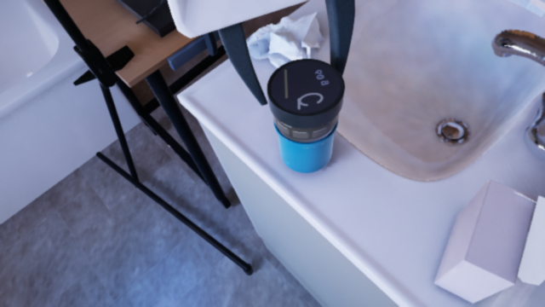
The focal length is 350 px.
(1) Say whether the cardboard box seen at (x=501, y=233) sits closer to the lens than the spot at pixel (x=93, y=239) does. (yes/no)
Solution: yes
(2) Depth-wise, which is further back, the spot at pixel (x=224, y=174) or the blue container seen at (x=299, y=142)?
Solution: the spot at pixel (x=224, y=174)
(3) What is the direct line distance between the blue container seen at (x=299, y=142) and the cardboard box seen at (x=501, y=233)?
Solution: about 19.4 centimetres
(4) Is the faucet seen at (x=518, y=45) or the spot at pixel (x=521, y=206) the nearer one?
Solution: the spot at pixel (x=521, y=206)
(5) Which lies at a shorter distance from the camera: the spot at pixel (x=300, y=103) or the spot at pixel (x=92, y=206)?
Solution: the spot at pixel (x=300, y=103)
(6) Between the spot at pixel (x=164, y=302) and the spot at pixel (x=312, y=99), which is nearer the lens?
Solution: the spot at pixel (x=312, y=99)
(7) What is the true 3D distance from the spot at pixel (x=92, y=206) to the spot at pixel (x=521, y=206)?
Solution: about 139.3 centimetres
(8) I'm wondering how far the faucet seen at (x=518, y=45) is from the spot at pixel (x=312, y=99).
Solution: about 27.3 centimetres
